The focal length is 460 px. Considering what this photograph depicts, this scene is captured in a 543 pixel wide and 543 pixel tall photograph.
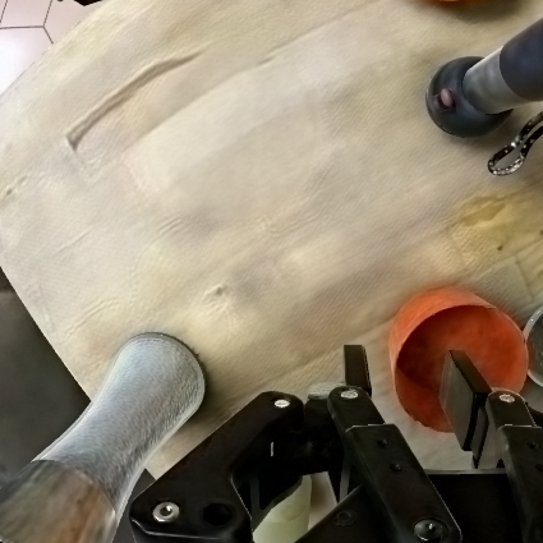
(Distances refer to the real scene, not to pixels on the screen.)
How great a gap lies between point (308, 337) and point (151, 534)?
20.4cm

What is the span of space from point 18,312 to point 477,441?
591 millimetres

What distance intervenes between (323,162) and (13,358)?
459 mm

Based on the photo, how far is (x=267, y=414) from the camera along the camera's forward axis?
0.360 ft

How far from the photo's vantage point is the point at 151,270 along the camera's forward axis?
272 millimetres

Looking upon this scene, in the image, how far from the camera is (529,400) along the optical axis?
26.1 centimetres

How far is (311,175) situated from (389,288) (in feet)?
0.254

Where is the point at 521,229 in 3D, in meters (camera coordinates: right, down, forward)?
(0.143, -0.030, 0.241)

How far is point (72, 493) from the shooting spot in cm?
14.3

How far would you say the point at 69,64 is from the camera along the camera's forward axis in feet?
0.823

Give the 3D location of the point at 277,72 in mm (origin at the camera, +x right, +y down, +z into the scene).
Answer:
(1, -111, 240)

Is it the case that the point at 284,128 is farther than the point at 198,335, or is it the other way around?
the point at 198,335

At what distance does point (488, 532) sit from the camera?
0.070 m

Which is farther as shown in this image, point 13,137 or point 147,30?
point 13,137

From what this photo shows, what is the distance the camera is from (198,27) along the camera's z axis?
0.785 feet

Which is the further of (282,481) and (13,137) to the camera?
(13,137)

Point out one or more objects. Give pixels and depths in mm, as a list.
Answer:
- pocket flashlight (461,91): 187 mm

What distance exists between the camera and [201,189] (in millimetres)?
259
